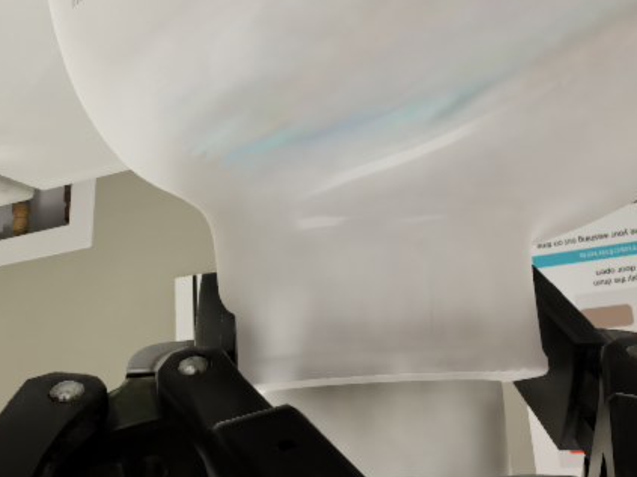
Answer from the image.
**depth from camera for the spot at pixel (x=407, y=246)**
5.1 inches

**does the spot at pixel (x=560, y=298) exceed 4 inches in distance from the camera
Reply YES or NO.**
YES

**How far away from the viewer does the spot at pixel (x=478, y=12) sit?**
4.7 inches

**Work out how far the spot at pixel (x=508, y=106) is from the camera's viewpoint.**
4.5 inches

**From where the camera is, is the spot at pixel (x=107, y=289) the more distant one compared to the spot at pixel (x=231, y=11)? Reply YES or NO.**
YES

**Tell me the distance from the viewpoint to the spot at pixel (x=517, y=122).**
4.5 inches

